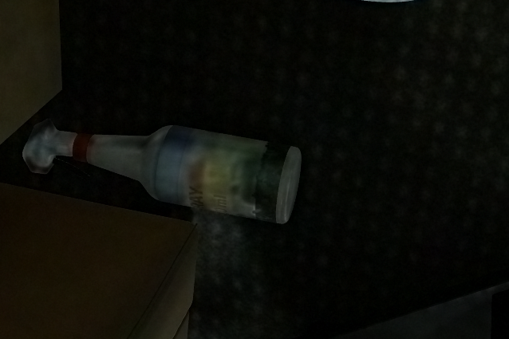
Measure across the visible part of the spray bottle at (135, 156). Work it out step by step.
Physical size ≈ 30.8 cm
Opposite edges: (28, 137), (298, 187)
Size in pixels = √((298 - 28)² + (187 - 137)²) = 275 px
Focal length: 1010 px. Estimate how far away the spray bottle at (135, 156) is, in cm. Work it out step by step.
Distance from the camera = focal length · physical size / size in pixels = 1010 · 30.8 / 275 = 113.1 cm
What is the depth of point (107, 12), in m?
1.10
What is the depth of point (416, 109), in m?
1.08
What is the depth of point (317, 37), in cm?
107.3
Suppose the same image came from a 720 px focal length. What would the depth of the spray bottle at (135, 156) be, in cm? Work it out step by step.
Distance from the camera = focal length · physical size / size in pixels = 720 · 30.8 / 275 = 80.6 cm
